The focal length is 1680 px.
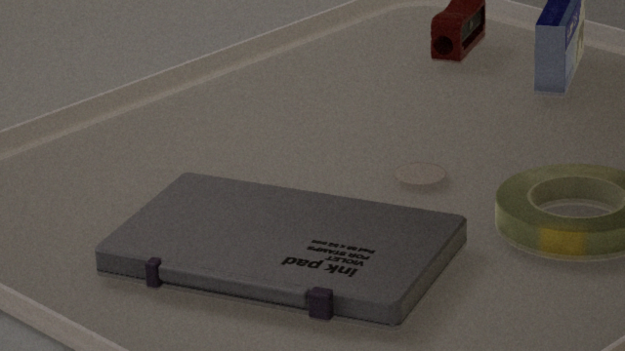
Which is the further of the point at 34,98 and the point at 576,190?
the point at 34,98

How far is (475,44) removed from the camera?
68.5 centimetres

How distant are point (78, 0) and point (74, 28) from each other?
0.128 ft

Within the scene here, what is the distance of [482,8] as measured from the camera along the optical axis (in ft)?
2.27

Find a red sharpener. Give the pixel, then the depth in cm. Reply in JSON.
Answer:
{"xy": [461, 24], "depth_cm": 66.5}

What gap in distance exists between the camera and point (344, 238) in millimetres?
515

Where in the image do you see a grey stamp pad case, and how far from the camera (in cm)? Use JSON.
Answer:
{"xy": [389, 265], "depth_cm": 49.8}

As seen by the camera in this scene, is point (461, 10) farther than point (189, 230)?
Yes

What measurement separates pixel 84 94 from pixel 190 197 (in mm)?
137

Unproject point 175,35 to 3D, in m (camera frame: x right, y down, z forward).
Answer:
(-0.059, -0.061, 0.725)

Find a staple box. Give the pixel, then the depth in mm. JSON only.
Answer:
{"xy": [557, 59], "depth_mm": 631}

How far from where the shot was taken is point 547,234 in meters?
0.52

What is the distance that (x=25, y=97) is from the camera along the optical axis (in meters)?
0.67

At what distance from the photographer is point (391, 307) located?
18.81 inches

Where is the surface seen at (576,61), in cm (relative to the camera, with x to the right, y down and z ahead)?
(10.4, -4.5, 66.2)

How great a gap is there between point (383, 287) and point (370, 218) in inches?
1.77

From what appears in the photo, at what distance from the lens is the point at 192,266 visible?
1.648 ft

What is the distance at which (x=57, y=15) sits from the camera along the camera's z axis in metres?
0.76

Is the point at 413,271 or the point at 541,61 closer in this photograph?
the point at 413,271

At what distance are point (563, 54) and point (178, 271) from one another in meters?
0.20
